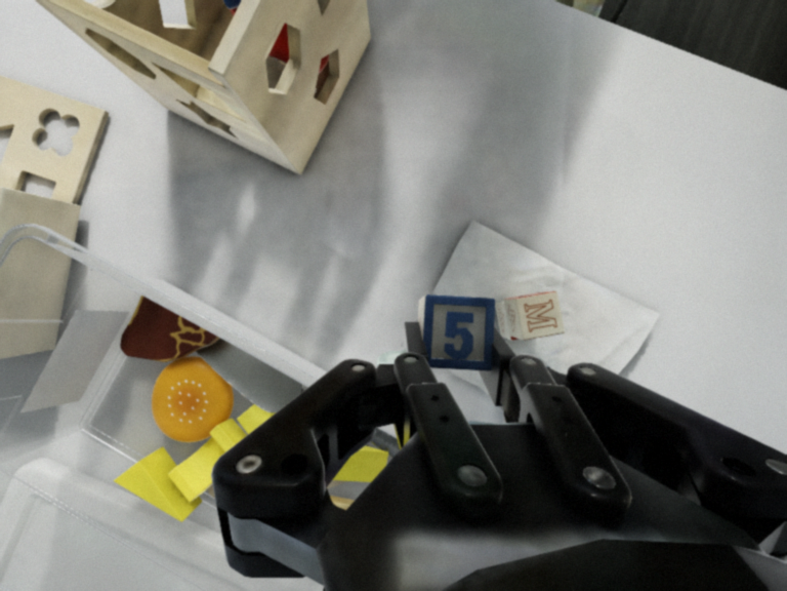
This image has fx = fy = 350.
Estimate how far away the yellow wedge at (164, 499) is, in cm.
28.4
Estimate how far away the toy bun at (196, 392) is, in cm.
29.3
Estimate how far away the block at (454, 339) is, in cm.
14.2
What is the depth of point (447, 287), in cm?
30.7
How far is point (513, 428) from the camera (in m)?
0.10
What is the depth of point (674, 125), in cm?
31.5
